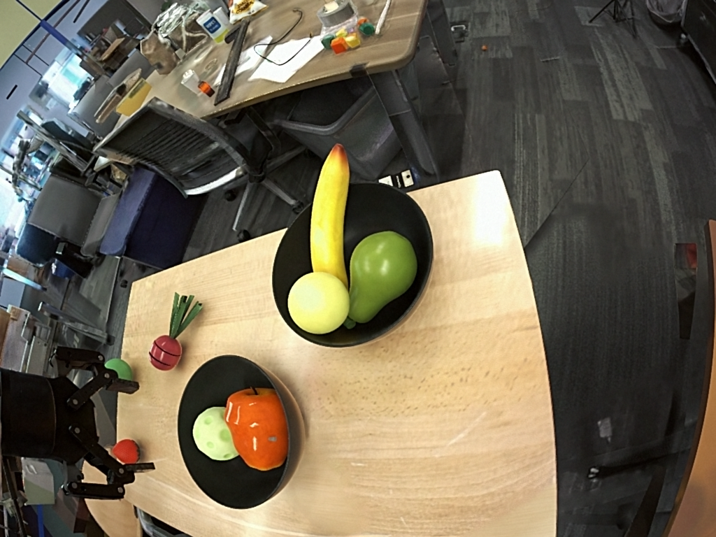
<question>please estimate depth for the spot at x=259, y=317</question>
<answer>Around 41.5 cm.</answer>
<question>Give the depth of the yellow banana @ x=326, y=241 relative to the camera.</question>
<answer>Around 33.8 cm.</answer>
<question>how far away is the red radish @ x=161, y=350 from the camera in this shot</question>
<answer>Around 41.7 cm.</answer>
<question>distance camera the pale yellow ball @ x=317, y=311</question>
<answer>Around 29.0 cm.</answer>
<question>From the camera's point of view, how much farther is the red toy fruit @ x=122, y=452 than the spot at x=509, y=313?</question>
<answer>Around 10.1 cm.</answer>
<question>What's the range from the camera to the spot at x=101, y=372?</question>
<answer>Around 26.0 cm.</answer>
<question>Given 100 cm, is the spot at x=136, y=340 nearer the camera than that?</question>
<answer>Yes.</answer>
